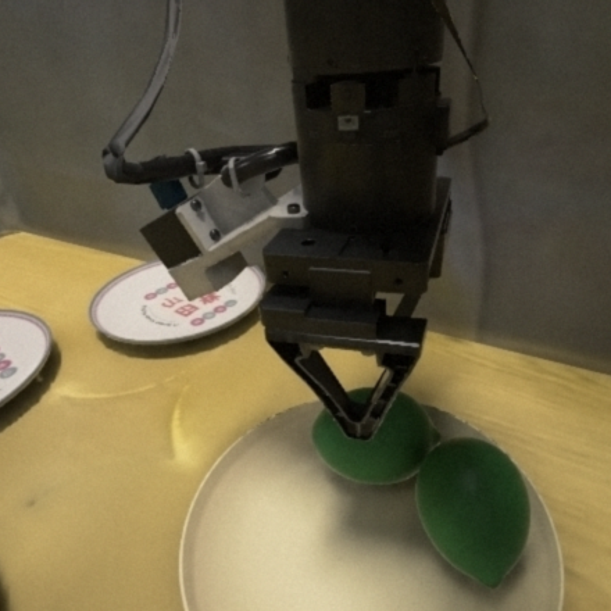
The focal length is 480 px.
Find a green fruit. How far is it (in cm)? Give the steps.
Position in the image: (457, 474)
Opposite edges: (436, 547), (516, 467)
Size in the image = sqrt((516 - 436)^2 + (547 - 467)^2) = 113 px
True size ≈ 5.8 cm
Depth = focal length * true size / size in the image = 480 * 5.8 / 113 = 24.6 cm
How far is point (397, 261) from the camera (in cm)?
16.7
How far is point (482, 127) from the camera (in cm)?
17.8
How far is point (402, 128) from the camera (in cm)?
16.8
